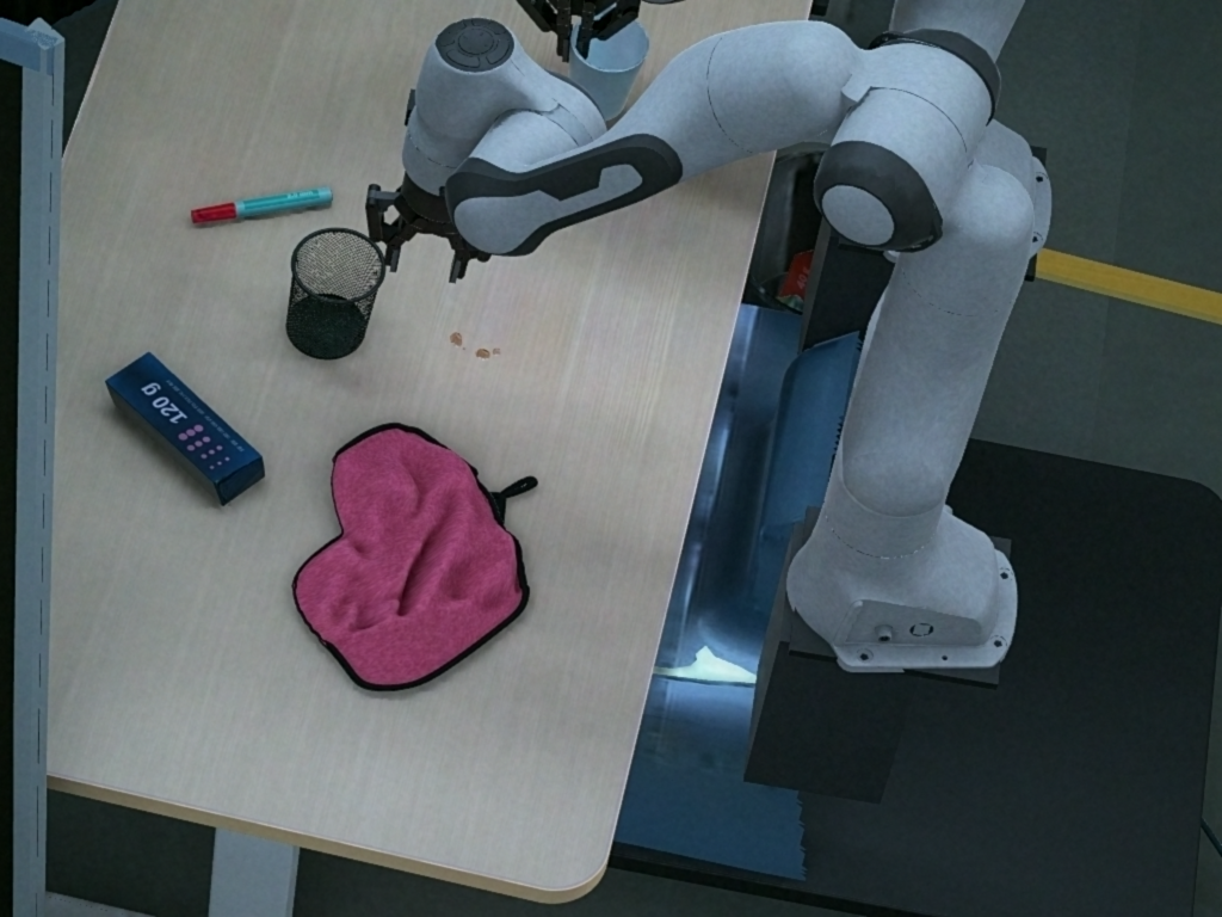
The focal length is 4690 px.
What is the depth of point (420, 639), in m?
4.44
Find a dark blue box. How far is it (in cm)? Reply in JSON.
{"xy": [150, 402], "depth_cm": 453.7}
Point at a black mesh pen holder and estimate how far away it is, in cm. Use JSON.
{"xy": [329, 325], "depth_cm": 465.5}
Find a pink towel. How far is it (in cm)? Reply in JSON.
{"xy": [376, 579], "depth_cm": 446.7}
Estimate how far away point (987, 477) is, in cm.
524.3
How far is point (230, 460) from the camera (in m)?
4.51
